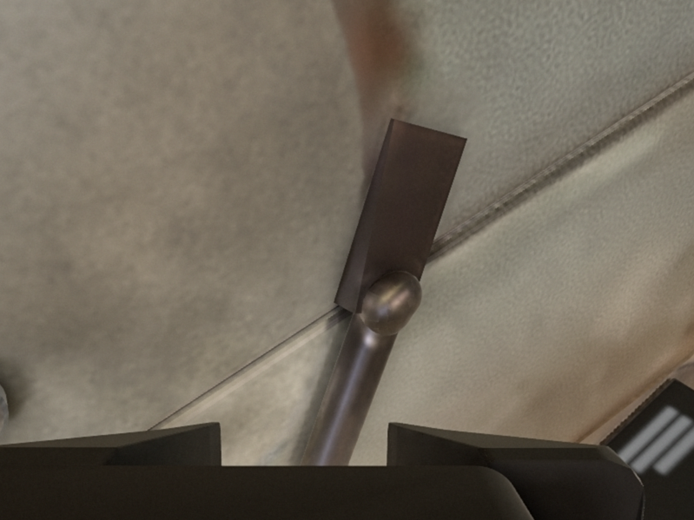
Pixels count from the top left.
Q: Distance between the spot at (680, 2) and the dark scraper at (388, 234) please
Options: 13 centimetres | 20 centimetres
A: 13 centimetres
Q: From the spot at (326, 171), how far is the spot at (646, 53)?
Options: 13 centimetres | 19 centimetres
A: 13 centimetres
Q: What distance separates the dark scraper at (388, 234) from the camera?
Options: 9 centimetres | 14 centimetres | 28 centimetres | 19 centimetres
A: 19 centimetres
